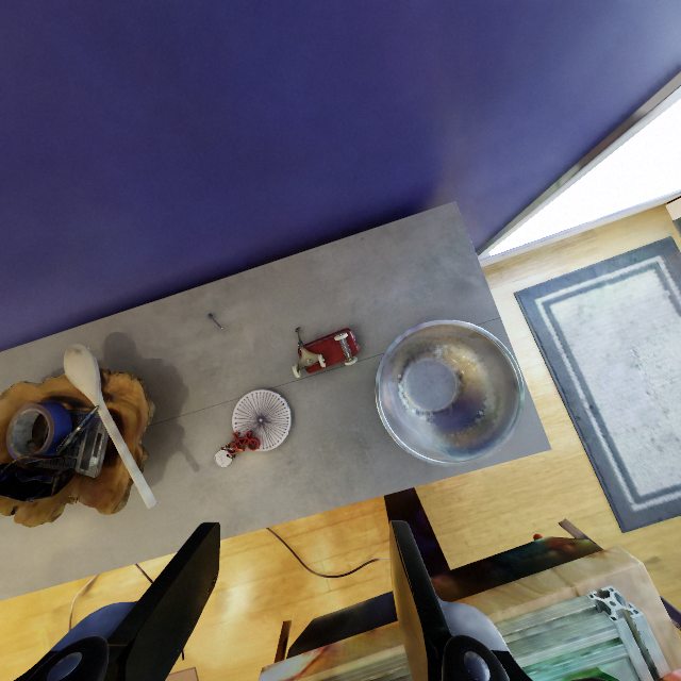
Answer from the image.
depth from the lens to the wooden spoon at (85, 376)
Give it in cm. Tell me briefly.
The wooden spoon at (85, 376) sits 38.4 centimeters from the camera.
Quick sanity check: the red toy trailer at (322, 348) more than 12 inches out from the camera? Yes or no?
yes
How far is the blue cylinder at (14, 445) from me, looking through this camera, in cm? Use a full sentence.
The camera is separated from the blue cylinder at (14, 445) by 38.4 centimeters.
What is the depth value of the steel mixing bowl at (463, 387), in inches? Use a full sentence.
From the lens, the steel mixing bowl at (463, 387) is about 14.9 inches away.
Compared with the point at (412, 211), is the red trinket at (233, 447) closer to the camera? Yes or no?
yes
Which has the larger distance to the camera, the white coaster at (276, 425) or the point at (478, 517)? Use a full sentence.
Between the white coaster at (276, 425) and the point at (478, 517), the object deeper in the scene is the point at (478, 517).
